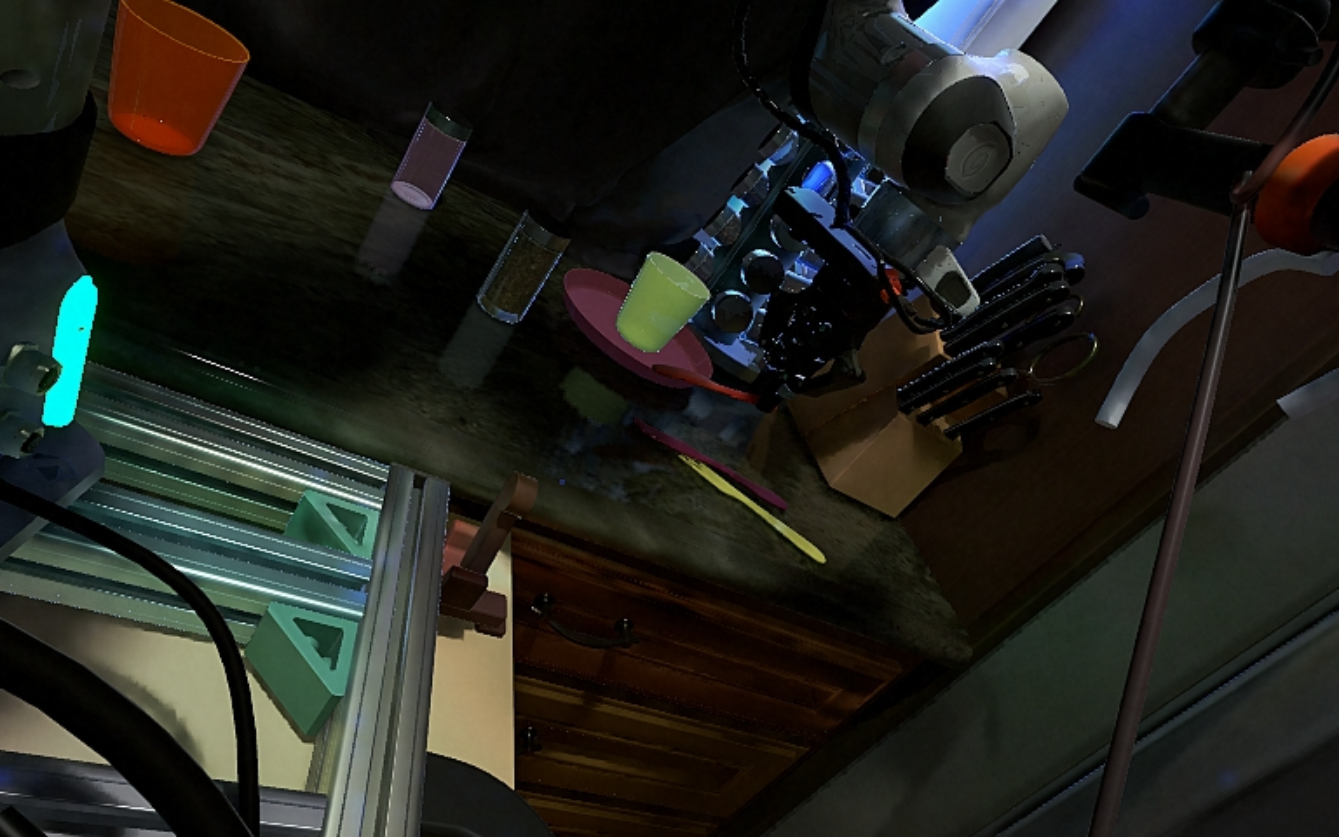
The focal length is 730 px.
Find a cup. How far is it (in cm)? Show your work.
Position in the image: (670, 288)
Endpoints: (632, 282), (681, 327)
Size in the image = √((681 - 632)² + (327 - 282)²) = 67 px
Real size ≈ 6.7 cm
Depth = focal length · real size / size in the image = 730 · 6.7 / 67 = 73.0 cm
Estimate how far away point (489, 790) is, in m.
0.317
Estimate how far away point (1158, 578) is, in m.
0.207
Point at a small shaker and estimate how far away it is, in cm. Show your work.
Position in the image: (525, 278)
Endpoints: (495, 263), (538, 289)
Size in the image = √((538 - 495)² + (289 - 263)²) = 50 px
Real size ≈ 4.2 cm
Depth = focal length · real size / size in the image = 730 · 4.2 / 50 = 61.3 cm
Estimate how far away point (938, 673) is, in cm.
73.1
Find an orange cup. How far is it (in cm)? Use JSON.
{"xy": [157, 60], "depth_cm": 47.6}
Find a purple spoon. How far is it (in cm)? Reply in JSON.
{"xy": [670, 440], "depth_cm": 63.4}
